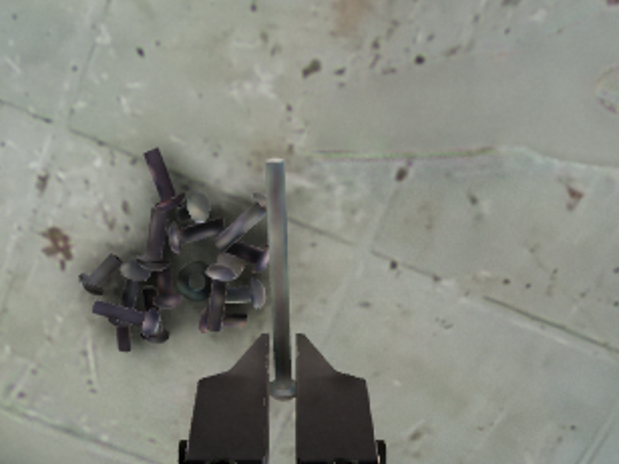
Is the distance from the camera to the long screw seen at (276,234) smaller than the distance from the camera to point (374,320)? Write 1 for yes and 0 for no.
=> 1
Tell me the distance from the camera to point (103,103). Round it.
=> 0.26m.
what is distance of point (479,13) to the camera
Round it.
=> 0.25m.
